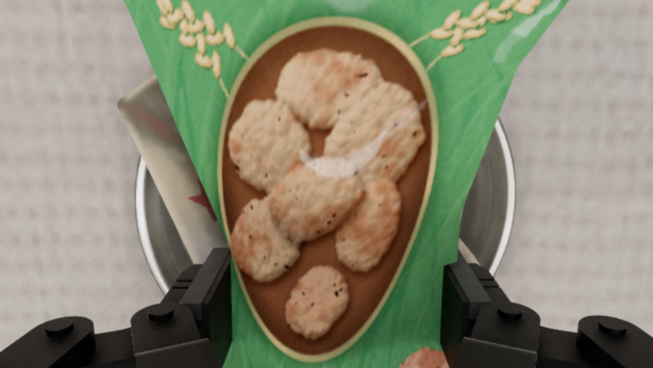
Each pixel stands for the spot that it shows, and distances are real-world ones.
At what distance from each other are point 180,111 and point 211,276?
4.1cm

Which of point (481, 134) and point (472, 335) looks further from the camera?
point (481, 134)

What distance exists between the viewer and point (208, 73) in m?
0.118

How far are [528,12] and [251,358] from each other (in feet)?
0.356

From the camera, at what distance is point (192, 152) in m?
0.131

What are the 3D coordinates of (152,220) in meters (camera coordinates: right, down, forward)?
(-0.066, 0.014, 0.201)

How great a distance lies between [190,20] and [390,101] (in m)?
0.047

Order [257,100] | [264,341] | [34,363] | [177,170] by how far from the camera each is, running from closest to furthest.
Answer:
1. [34,363]
2. [257,100]
3. [264,341]
4. [177,170]

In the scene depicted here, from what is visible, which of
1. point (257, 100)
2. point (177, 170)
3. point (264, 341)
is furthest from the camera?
point (177, 170)

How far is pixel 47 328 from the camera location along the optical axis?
10.3cm

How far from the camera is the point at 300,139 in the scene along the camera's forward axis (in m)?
0.114

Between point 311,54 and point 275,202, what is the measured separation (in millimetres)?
34

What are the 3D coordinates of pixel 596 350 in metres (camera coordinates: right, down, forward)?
(0.050, 0.031, 0.099)

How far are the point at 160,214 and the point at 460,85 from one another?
5.13 inches

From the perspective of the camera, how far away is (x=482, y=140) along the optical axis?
0.422 ft

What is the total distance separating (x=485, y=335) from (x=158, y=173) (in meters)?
0.118

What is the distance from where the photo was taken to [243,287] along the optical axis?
0.457ft

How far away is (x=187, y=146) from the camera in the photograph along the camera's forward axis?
13.1 centimetres

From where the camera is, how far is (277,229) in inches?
4.94

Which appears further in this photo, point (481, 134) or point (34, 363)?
point (481, 134)

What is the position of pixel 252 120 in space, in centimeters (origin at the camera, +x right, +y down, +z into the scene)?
(-1.6, -1.4, 11.7)

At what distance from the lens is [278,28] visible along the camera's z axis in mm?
112

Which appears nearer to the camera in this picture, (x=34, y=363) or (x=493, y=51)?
(x=34, y=363)
